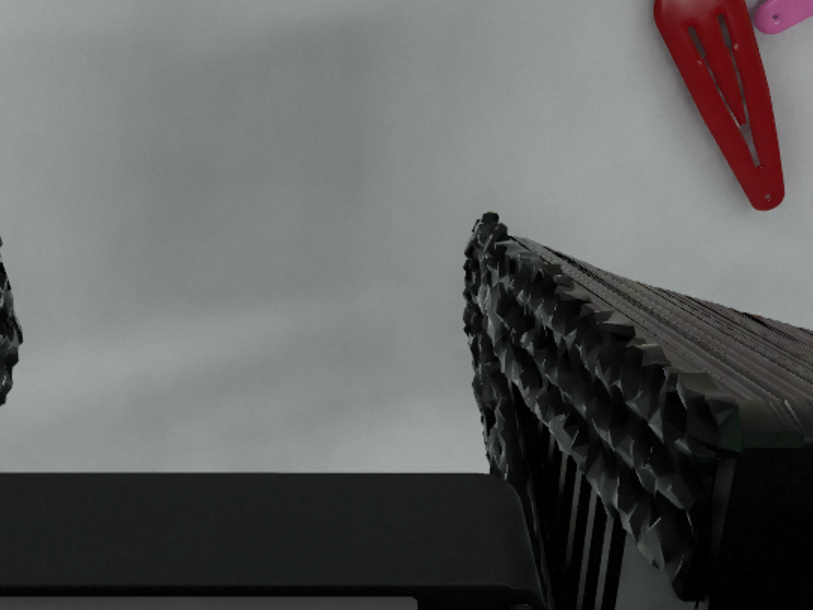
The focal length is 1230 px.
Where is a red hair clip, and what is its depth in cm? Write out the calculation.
Position in the image: (678, 3)
Endpoints: (695, 104), (764, 70)
Size in the image = √((764 - 695)² + (104 - 70)²) = 77 px
Physical size ≈ 1.1 cm
Distance = focal length · physical size / size in the image = 1230 · 1.1 / 77 = 17.6 cm
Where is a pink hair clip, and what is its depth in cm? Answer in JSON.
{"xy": [792, 0], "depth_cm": 18.3}
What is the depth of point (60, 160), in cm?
19.6
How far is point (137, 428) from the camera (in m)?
0.219
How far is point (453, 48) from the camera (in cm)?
18.9
